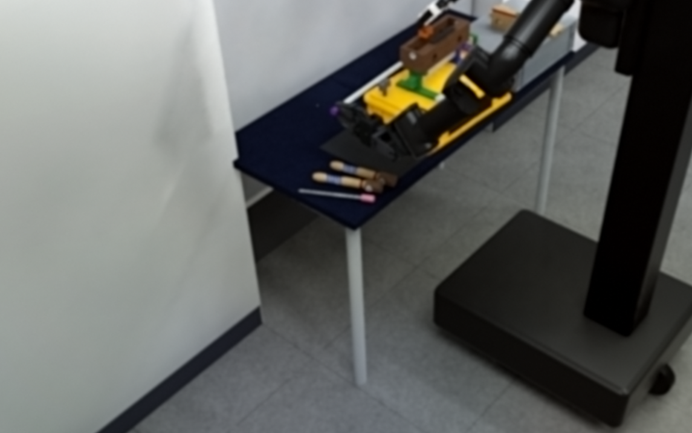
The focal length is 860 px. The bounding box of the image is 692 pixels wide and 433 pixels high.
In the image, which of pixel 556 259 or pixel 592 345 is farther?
pixel 556 259

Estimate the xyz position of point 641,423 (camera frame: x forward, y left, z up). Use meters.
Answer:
(2.777, -0.959, -0.672)

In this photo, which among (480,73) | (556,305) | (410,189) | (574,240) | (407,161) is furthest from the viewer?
(410,189)

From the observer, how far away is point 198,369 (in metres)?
2.994

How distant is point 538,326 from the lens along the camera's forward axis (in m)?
2.762

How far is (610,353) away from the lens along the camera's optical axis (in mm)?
2664

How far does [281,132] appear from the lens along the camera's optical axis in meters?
2.794

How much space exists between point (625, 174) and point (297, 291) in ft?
4.569

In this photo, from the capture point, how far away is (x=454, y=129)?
8.930 feet

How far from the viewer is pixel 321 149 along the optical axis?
8.899 feet

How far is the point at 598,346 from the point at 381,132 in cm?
102.1

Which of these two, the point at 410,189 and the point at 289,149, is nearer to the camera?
the point at 289,149

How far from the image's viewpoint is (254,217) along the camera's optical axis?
330.8cm

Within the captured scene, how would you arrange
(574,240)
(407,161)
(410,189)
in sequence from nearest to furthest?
(407,161) → (574,240) → (410,189)

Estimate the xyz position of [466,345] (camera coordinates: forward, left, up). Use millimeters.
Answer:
(3064, -432, -459)

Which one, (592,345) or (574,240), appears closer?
(592,345)

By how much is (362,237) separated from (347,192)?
3.281ft

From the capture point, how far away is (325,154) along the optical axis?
8.831ft

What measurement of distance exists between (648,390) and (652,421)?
0.338ft

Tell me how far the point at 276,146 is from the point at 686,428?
63.02 inches

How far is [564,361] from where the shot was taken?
104.47 inches

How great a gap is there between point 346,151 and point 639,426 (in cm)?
130.0

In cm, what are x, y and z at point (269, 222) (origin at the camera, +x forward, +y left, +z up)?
(339.7, 30.1, -2.3)
